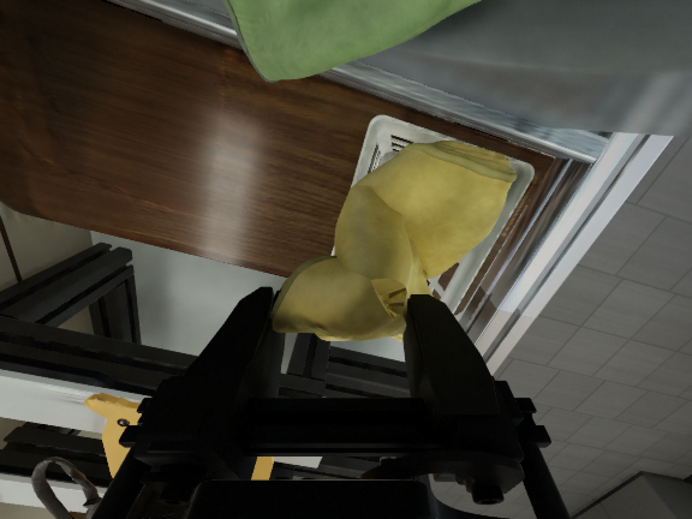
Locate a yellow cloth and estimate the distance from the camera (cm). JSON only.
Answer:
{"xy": [397, 249], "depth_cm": 8.1}

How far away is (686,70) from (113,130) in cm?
29.9

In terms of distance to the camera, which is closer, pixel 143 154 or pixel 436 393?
pixel 436 393

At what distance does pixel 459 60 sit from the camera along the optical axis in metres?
0.092

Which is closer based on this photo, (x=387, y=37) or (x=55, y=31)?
(x=387, y=37)

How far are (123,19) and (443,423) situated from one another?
0.922 feet

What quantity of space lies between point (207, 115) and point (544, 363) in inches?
75.03

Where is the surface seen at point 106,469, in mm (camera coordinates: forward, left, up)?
(311, 259, -229)

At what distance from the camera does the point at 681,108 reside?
0.069 metres

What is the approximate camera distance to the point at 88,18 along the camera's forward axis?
0.184 m

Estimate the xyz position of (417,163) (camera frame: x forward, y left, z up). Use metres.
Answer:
(0.087, -0.024, 0.031)

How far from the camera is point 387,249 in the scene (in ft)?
0.263

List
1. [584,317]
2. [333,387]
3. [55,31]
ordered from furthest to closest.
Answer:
[584,317] → [333,387] → [55,31]

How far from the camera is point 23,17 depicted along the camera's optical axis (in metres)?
0.186

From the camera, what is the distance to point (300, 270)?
0.282 feet

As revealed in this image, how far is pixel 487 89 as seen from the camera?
0.118 meters

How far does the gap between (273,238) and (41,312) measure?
0.231 metres

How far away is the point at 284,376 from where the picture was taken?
26.3 centimetres
